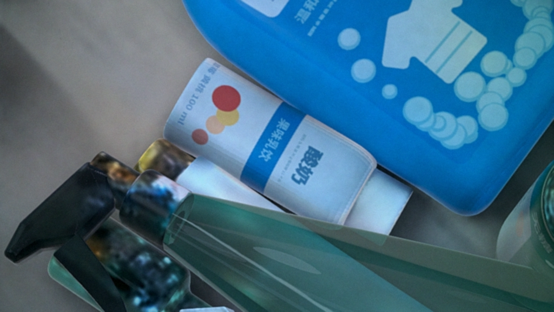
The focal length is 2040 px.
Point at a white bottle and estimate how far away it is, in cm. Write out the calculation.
Position in the image: (214, 123)
Edges: (181, 95), (357, 197)
Size in the image = √((357 - 181)² + (197 - 95)²) = 203 px
Real size ≈ 10.4 cm
Distance from the camera = focal length × real size / size in the image = 2040 × 10.4 / 203 = 104.5 cm
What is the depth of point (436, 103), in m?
1.024
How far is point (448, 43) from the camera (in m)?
1.030
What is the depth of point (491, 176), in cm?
102.0
